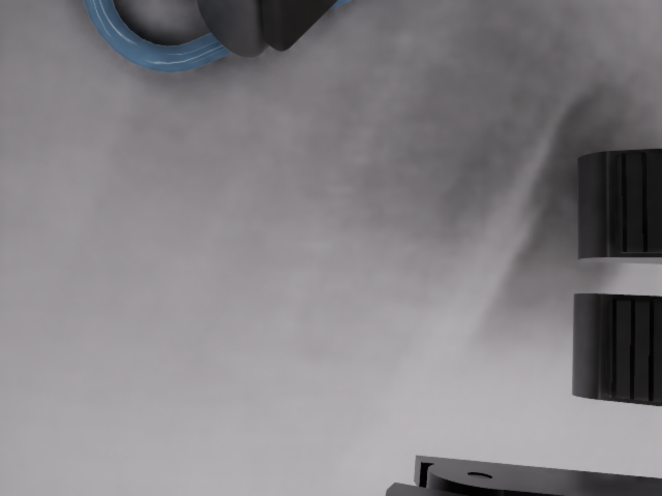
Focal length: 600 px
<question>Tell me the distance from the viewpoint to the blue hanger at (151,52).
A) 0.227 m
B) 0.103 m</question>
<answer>B) 0.103 m</answer>
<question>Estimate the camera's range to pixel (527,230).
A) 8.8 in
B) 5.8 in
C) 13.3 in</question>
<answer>B) 5.8 in</answer>
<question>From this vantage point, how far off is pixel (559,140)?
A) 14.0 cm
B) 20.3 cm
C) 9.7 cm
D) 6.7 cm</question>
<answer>A) 14.0 cm</answer>
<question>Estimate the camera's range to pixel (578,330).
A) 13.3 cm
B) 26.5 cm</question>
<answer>A) 13.3 cm</answer>
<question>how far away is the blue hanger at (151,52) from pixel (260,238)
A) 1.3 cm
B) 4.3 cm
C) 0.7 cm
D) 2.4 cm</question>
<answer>B) 4.3 cm</answer>
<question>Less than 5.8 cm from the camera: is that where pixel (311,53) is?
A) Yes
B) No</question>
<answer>B) No</answer>
